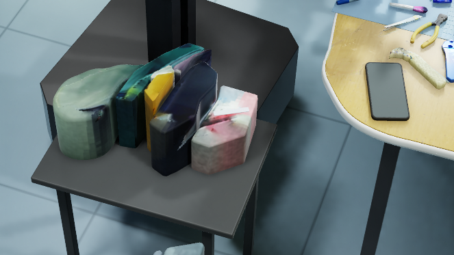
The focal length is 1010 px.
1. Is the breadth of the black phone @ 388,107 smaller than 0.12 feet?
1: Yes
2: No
2: No
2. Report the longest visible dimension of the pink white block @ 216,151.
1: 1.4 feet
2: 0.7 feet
2: 0.7 feet
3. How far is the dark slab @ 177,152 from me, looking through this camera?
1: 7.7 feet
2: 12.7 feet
1: 7.7 feet
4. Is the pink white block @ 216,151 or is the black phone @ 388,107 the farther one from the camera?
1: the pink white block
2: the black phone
1: the pink white block
